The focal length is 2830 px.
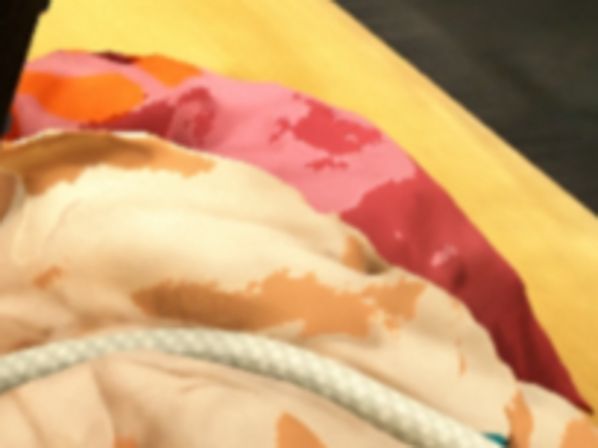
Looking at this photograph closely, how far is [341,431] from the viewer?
737 mm

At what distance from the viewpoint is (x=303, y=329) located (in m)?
0.753

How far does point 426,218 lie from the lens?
32.66 inches

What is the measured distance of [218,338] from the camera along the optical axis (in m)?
0.747

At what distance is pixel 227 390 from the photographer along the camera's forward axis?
0.725 metres

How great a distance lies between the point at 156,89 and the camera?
2.636ft

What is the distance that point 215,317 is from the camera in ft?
2.466

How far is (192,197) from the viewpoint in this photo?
0.772m

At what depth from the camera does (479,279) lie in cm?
84.4
